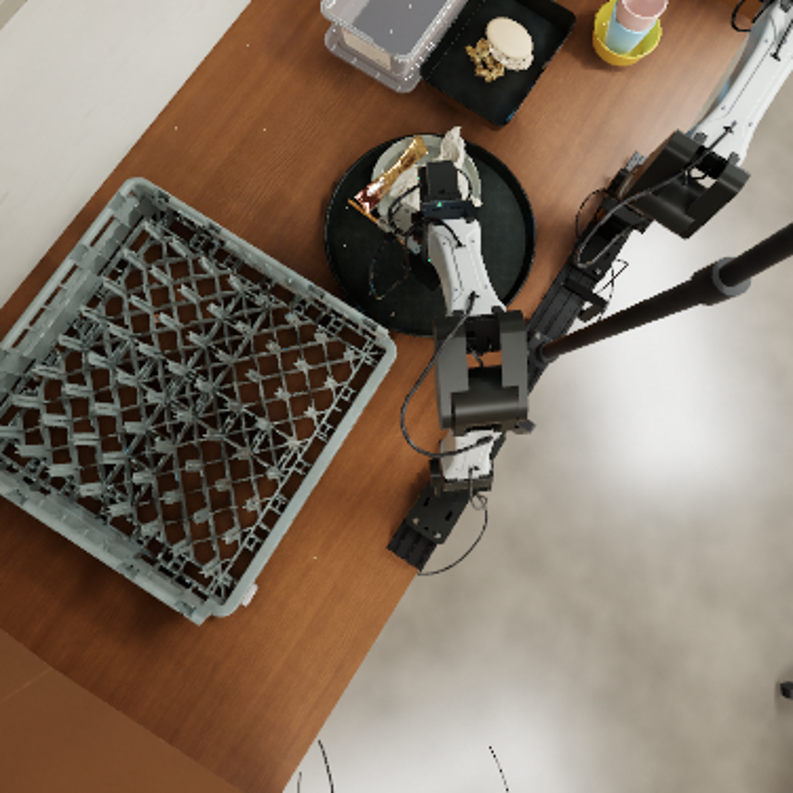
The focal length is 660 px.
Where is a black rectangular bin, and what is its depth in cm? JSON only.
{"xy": [551, 30], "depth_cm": 122.3}
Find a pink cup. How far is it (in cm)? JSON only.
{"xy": [652, 3], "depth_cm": 114.1}
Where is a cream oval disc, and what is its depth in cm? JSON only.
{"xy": [500, 39], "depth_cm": 117.5}
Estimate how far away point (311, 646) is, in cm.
100.8
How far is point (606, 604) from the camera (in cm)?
174.5
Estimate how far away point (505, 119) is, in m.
1.185
